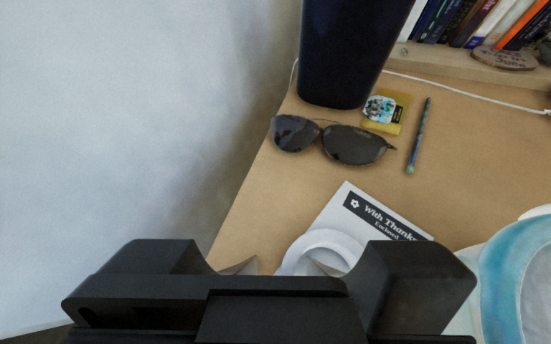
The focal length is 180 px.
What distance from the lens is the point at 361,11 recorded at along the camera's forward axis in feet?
0.557

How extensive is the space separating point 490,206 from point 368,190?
0.124m

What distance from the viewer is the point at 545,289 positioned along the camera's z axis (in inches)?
3.48

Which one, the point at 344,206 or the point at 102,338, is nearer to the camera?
the point at 102,338

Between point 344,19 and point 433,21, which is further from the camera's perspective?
point 433,21

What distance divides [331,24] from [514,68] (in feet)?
1.060

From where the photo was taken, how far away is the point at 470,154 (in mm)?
221

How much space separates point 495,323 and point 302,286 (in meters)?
0.110

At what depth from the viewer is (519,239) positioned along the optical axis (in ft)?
0.305

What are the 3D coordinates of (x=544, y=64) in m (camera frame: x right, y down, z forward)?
(0.433, -0.174, 0.283)

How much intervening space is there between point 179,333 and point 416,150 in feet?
0.899

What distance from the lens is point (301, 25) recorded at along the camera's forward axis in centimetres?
21.2

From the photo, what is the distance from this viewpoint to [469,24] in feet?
0.943

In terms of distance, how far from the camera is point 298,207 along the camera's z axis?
0.193 metres

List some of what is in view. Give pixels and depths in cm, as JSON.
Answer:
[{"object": "yellow packet", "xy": [391, 127], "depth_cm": 24.5}, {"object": "white round tape roll", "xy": [300, 246], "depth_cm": 14.6}, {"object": "white cable", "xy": [455, 89], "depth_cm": 28.1}, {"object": "pale book", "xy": [498, 32], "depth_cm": 28.8}, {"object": "sunglasses", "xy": [292, 138], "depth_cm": 22.6}]

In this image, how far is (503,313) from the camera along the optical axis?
0.078 metres

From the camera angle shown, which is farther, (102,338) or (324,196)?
(324,196)

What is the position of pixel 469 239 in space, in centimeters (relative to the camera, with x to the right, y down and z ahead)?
(18.9, 6.6, 17.1)
